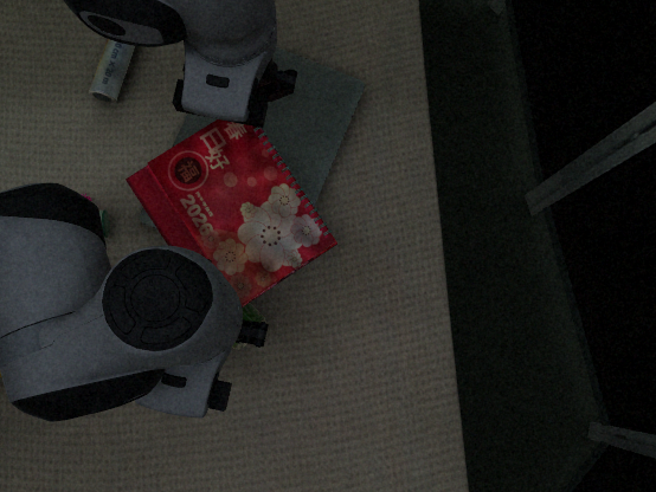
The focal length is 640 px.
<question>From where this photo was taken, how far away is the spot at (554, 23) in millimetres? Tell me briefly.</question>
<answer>The spot at (554, 23) has a depth from the camera of 1428 mm.</answer>
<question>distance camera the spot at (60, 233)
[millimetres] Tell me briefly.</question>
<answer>The spot at (60, 233) lies at roughly 469 mm from the camera.</answer>
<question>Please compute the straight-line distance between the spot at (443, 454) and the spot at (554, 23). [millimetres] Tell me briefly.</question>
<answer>distance from the spot at (443, 454) to the spot at (554, 23) is roughly 1023 mm</answer>
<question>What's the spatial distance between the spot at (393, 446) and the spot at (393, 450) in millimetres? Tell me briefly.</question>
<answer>Between the spot at (393, 446) and the spot at (393, 450), the distance is 4 mm.</answer>
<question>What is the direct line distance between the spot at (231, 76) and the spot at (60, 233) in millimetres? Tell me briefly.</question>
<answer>Between the spot at (231, 76) and the spot at (60, 233), the distance is 227 mm.</answer>
